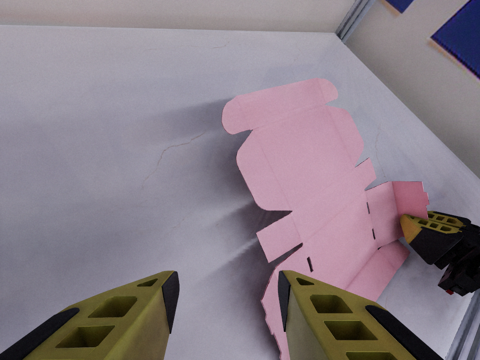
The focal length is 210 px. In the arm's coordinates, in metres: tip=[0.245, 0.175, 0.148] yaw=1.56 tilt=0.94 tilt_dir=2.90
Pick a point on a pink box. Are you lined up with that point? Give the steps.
Pink box: at (286, 169)
Going straight down, the gripper lands at: (192, 286)
Error right in the picture ≈ 0.086 m
Error up in the picture ≈ 0.120 m
Picture right, in the arm's axes = (cos(yaw), sin(yaw)) = (cos(1.56), sin(1.56)) = (0.011, 1.000)
Picture up, in the arm's axes = (-sin(yaw), cos(yaw)) = (-1.000, 0.011)
Move = error right × picture right + error up × picture up = 0.086 × (0.011, 1.000) + 0.120 × (-1.000, 0.011) = (-0.119, 0.087) m
Goal = tip + move = (0.245, 0.175) + (-0.119, 0.087) = (0.126, 0.262) m
Distance to move = √((-0.119)² + 0.087²) = 0.147 m
Lined up (within 0.02 m)? 0.147 ≥ 0.02, so no
